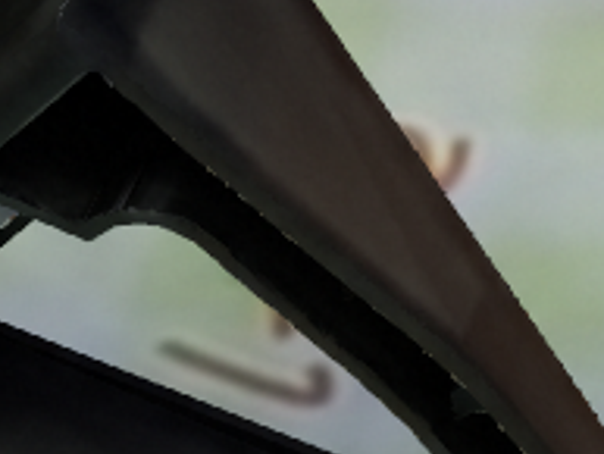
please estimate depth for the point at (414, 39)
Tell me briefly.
About 523 mm.
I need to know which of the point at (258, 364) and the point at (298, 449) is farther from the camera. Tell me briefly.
Probably the point at (258, 364).
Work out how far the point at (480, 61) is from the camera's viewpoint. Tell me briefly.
Its depth is about 518 mm.
